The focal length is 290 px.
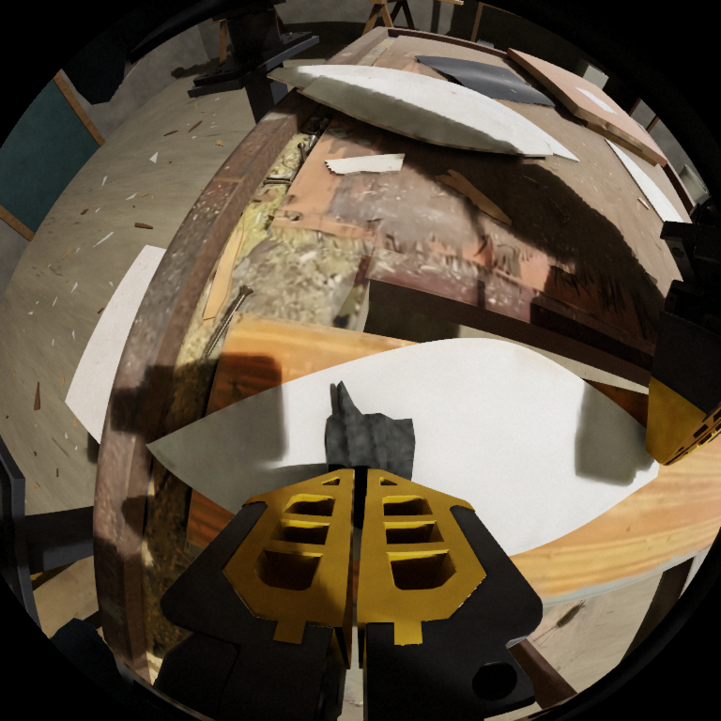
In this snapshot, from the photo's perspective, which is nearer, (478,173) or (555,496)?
(555,496)

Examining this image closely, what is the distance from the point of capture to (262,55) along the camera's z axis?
18.4cm

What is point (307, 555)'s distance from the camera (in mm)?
42

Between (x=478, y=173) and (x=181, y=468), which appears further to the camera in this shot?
(x=478, y=173)

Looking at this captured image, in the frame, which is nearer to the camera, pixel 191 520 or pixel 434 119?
pixel 191 520

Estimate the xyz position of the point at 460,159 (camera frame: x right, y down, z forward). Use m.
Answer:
(0.067, -0.135, 0.152)

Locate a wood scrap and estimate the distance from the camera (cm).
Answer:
(464, 185), 14.2 cm

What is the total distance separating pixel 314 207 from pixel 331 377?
0.10 m

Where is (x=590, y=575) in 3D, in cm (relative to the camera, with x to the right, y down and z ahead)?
(11.1, 10.3, 7.8)

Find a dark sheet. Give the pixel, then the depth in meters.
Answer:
(486, 74), 0.207 meters

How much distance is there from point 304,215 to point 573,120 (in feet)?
1.18

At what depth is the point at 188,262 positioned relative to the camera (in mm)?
120

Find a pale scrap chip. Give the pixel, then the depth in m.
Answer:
[374,167], 0.144 m

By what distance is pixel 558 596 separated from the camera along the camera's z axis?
0.259 feet

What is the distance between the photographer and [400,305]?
0.15 m

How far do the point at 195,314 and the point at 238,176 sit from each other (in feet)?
0.28

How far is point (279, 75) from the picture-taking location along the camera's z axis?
166mm

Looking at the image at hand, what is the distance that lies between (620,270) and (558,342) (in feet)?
0.27

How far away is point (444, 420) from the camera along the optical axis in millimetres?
99

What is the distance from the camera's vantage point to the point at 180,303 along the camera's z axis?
0.12 metres
